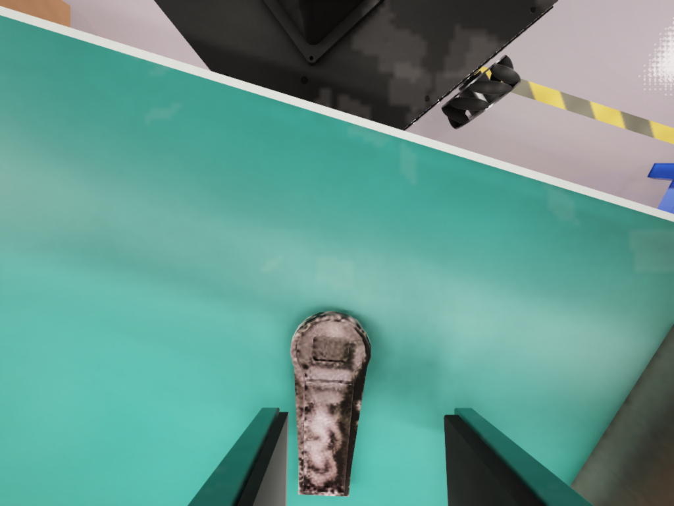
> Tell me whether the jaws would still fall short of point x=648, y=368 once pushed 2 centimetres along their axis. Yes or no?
no
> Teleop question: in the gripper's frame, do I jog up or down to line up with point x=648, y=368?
It's up.
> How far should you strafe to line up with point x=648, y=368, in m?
Looks like 0.074 metres right.
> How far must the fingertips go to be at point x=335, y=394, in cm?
roughly 1.6 centimetres
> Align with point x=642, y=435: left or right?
Right.
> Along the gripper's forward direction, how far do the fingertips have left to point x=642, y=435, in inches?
About 0.3 inches, forward only.
